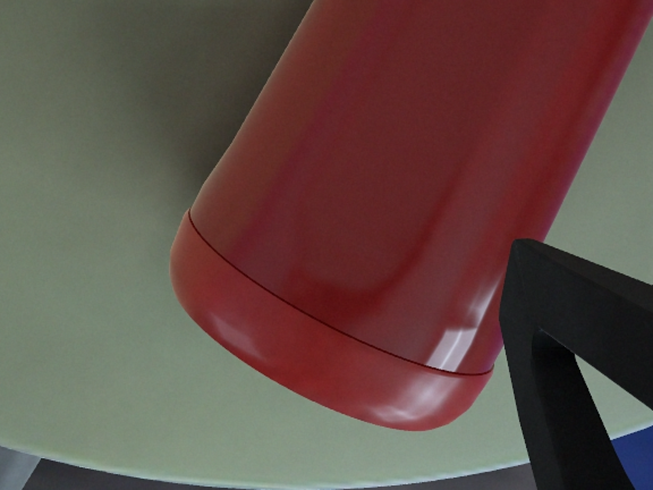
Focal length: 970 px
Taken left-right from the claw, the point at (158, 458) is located 1.8 centimeters left.
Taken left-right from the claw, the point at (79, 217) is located 3.7 centimeters left.
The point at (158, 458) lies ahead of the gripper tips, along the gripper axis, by 12.0 centimeters.
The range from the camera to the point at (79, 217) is 28.1 centimeters.
